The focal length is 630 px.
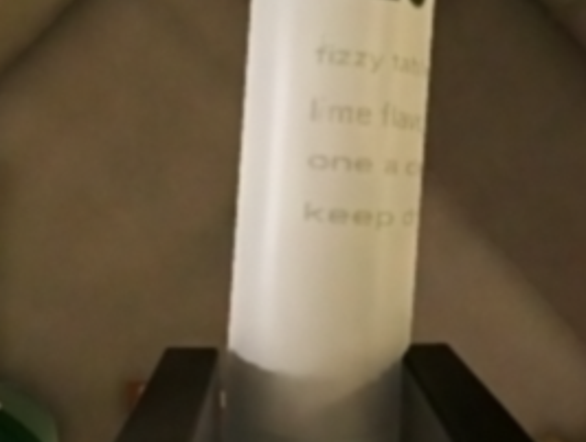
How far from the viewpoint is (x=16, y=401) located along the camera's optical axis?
0.211m

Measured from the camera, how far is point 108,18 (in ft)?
0.720

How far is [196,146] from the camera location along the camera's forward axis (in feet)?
0.746

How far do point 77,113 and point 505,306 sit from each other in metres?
0.173

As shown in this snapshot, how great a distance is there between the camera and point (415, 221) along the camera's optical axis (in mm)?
80

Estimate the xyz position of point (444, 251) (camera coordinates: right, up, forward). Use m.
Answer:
(0.056, -0.011, 0.239)

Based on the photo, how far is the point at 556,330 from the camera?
24.6cm

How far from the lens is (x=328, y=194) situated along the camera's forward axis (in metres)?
0.073

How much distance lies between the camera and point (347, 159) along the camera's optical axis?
0.072 meters

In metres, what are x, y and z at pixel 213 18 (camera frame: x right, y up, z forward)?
(-0.028, 0.073, 0.222)

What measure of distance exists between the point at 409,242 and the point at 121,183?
168mm

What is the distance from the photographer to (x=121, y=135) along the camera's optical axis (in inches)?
8.86

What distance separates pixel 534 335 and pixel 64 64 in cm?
20.0

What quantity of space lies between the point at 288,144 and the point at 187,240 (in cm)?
16.4

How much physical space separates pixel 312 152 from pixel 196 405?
0.097 ft

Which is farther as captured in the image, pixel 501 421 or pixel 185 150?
pixel 185 150

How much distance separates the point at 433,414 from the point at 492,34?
0.641 ft

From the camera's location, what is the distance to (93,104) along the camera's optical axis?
0.223 metres

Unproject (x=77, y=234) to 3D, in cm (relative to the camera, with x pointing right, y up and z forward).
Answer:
(-7.8, -0.4, 22.9)
